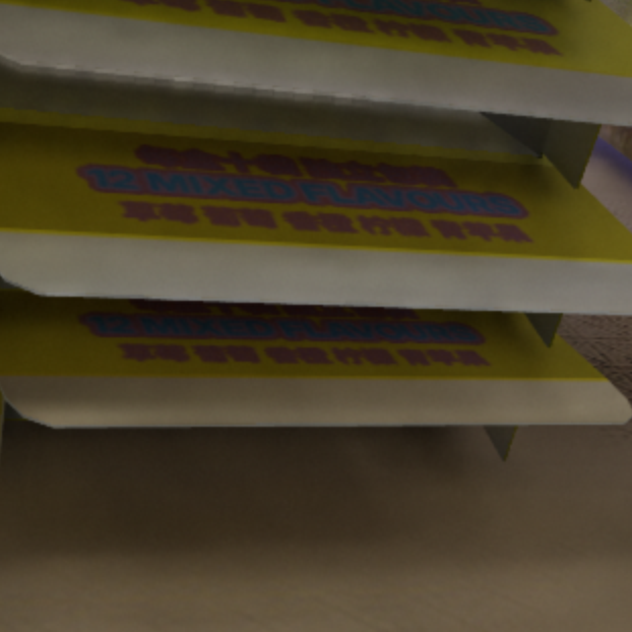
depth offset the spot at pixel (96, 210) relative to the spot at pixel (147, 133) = -23 millimetres
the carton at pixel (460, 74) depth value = 137 millimetres
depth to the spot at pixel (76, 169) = 145 millimetres
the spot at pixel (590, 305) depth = 150 millimetres
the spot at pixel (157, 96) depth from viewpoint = 174 millimetres
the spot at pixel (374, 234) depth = 151 millimetres
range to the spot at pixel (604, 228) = 171 millimetres
